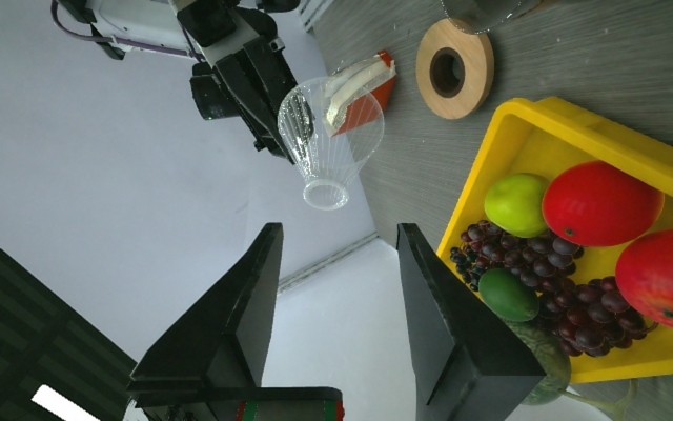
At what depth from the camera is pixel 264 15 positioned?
1.099ft

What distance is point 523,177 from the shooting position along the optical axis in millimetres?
301

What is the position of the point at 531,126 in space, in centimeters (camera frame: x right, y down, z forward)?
(22.1, -9.5, 28.9)

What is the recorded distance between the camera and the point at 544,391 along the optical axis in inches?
12.56

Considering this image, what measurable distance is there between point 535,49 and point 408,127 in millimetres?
256

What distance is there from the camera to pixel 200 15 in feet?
0.739

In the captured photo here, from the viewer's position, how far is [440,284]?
103mm

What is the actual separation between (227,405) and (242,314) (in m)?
0.026

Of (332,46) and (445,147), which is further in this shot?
(332,46)

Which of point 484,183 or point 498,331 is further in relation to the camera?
point 484,183

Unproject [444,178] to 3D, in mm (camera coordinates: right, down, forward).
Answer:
(203, -61, 481)

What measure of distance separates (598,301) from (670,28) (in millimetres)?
255

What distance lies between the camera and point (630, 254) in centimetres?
21.6

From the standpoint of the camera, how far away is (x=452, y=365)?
89mm

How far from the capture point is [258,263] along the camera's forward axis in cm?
11.1

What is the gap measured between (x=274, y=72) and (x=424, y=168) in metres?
0.370
